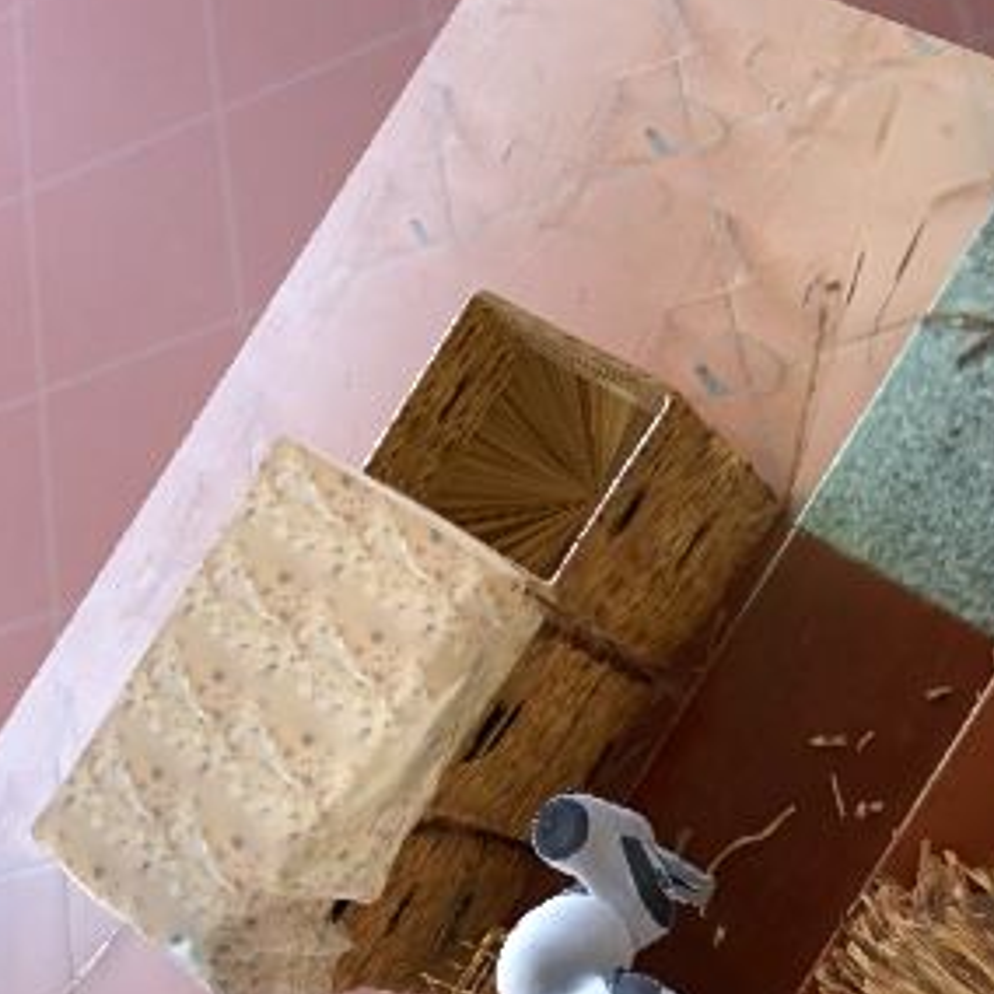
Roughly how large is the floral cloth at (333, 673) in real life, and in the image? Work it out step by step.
Actual size ≈ 56.6 cm
Opposite edges: (161, 948), (433, 515)
Size in the image = √((433 - 161)² + (948 - 515)²) = 511 px
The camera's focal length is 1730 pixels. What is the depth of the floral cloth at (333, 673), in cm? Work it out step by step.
Depth = focal length · actual size / size in the image = 1730 · 56.6 / 511 = 191.6 cm
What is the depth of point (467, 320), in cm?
215.1
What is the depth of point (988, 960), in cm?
173.3
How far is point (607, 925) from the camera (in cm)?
160.1
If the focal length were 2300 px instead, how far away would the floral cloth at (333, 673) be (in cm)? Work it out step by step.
Depth = focal length · actual size / size in the image = 2300 · 56.6 / 511 = 254.8 cm
